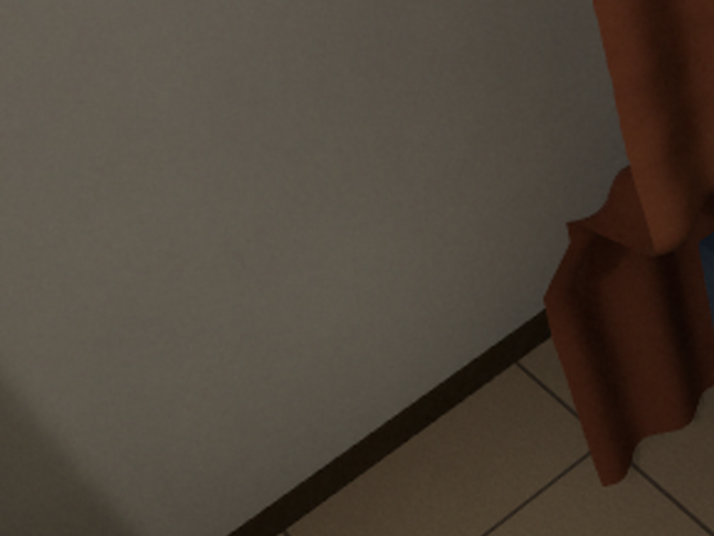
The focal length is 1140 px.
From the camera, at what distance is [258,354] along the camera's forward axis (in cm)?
162.1

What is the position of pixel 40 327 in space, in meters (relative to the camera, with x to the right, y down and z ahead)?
(-0.363, 0.071, 1.450)

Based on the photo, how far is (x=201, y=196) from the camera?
4.813ft

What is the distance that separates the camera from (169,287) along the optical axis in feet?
4.942

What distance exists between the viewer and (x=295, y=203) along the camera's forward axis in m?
1.536

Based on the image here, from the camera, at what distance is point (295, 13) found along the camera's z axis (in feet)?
4.629

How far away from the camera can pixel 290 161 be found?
1.503 meters

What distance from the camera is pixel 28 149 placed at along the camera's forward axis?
1.343 meters

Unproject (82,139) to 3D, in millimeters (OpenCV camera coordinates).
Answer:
(-297, -143, 1365)

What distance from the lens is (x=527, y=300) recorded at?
1830 millimetres

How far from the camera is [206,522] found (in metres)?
1.717
